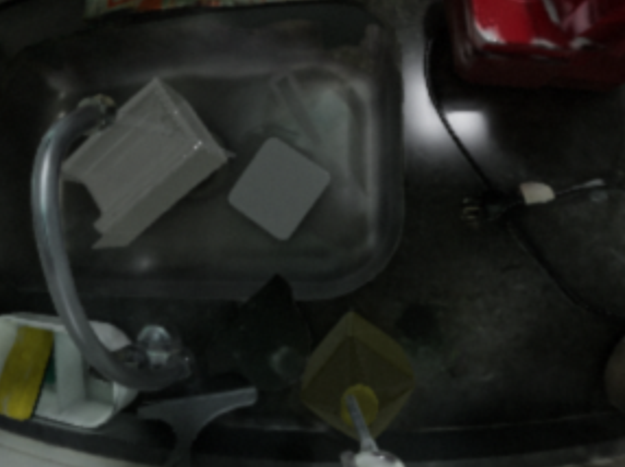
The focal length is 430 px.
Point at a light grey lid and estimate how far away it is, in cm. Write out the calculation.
Position in the image: (272, 184)
Edges: (254, 222), (302, 154)
Size in the image = √((302 - 254)² + (222 - 154)²) = 83 px
Real size ≈ 10.7 cm
Distance = focal length × real size / size in the image = 430 × 10.7 / 83 = 55.4 cm
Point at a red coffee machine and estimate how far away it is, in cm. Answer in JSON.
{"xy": [510, 18], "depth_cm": 29.5}
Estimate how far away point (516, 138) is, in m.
0.400
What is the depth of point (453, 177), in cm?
40.4
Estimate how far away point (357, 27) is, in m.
0.456
